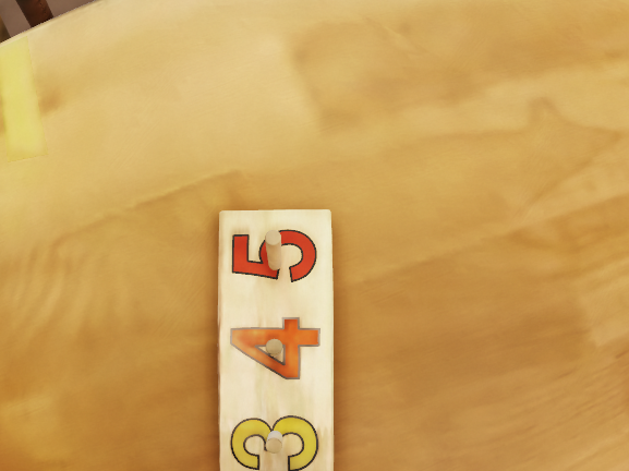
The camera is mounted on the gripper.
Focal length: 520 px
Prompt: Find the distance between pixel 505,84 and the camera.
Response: about 28.9 cm

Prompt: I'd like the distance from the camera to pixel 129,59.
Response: about 28.2 cm

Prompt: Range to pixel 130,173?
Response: about 26.6 cm

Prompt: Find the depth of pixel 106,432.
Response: about 23.4 cm

